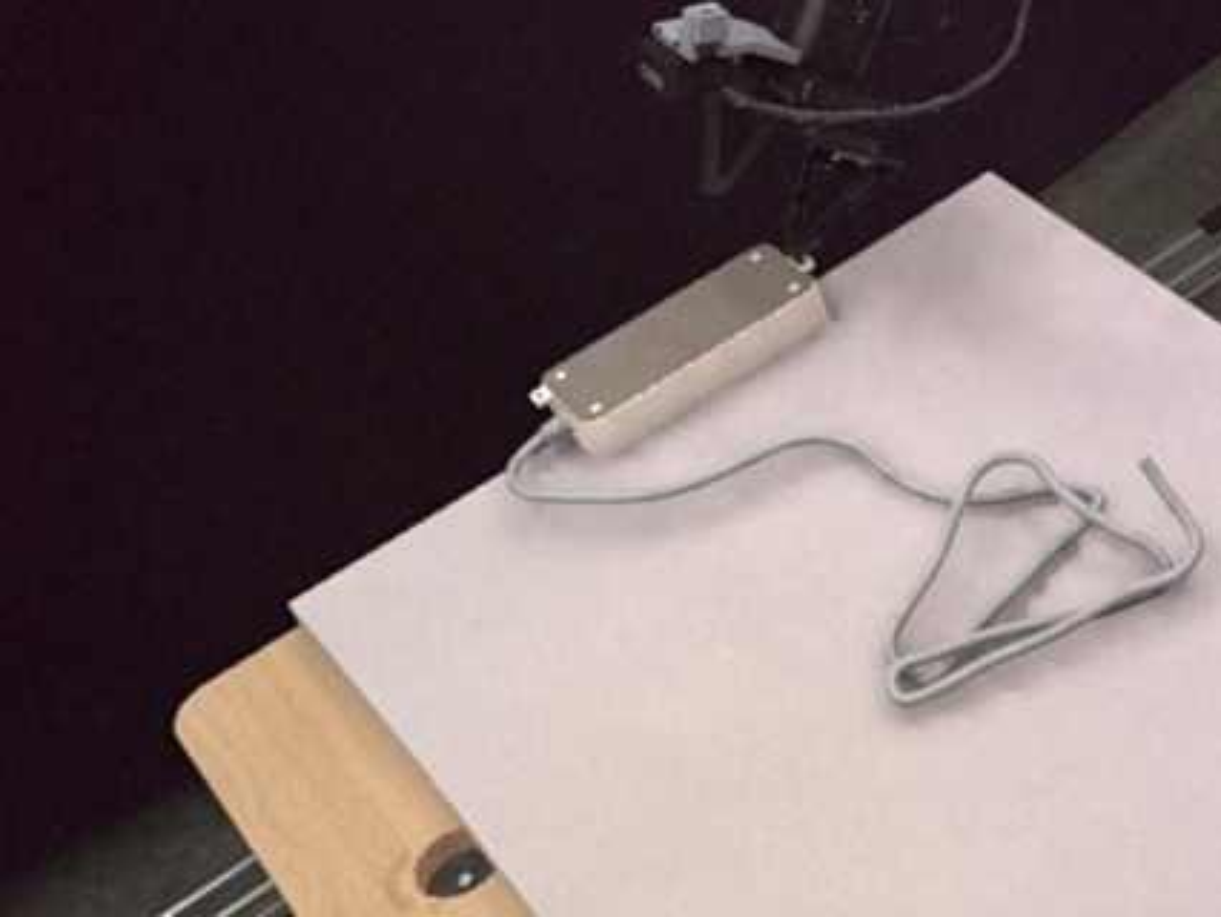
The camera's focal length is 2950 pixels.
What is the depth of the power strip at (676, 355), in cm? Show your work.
Physical span ≈ 18.4 cm
Edges: (545, 435), (810, 275)
Span in pixels = √((810 - 545)² + (435 - 275)²) = 310 px
Distance from the camera = focal length × physical span / span in pixels = 2950 × 18.4 / 310 = 175.1 cm
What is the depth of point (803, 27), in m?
1.680
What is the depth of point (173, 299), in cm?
242.5
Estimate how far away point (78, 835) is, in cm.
263.1
